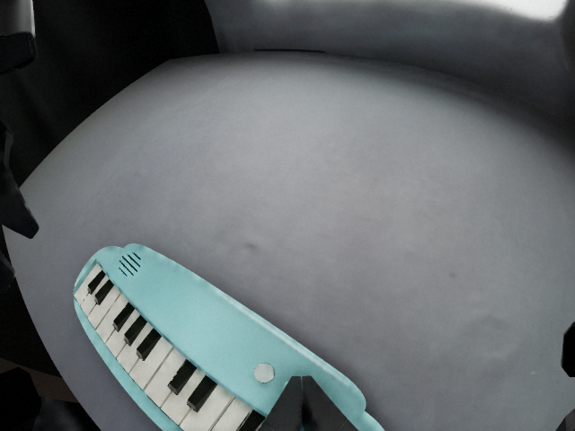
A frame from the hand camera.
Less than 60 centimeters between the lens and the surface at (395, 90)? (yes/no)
Yes.
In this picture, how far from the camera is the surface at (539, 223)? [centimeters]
15 centimeters.
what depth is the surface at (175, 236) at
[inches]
8 inches.
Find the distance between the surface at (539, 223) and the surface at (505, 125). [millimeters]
165 millimeters.
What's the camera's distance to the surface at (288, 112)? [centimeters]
29 centimeters.
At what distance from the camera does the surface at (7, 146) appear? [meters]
0.10 meters.
